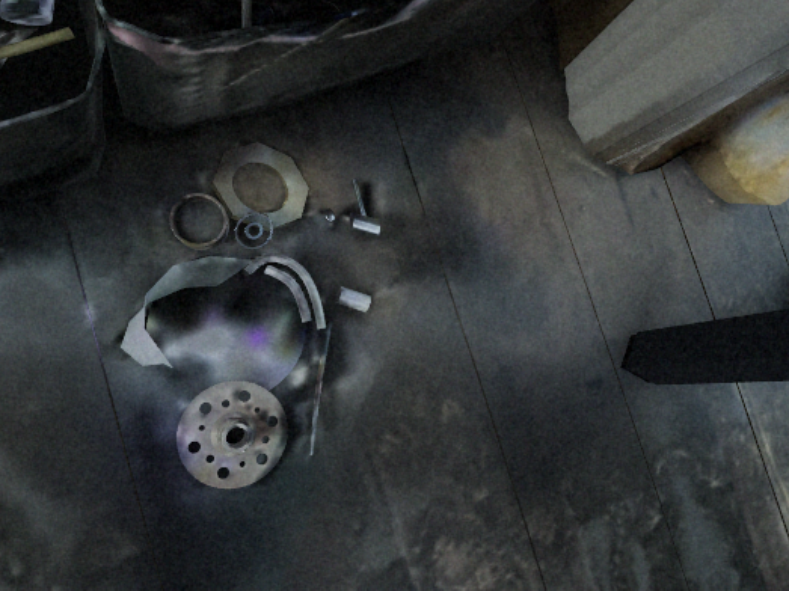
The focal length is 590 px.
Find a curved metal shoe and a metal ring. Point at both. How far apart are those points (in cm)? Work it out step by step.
Curved metal shoe: at (307, 300), depth ≈ 61.6 cm
Metal ring: at (183, 202), depth ≈ 58.1 cm
Difference in the image plane ≈ 15.0 cm
Depth difference = 61.6 − 58.1 = 3.5 cm
Straight-line distance = √(difference in the image plane² + depth difference²) = √(15.0² + 3.5²) = 15.4 cm
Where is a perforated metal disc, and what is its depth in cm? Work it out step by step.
Position in the image: (221, 392)
Opposite edges: (176, 434), (288, 434)
Apparent span = 288 − 176 = 112 px
Actual span ≈ 10.1 cm
Depth = focal length × actual span / apparent span = 590 × 10.1 / 112 = 53.2 cm
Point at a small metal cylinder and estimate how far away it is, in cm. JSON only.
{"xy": [371, 226], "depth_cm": 63.8}
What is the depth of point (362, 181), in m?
0.665
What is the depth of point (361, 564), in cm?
59.3
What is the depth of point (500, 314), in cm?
70.0
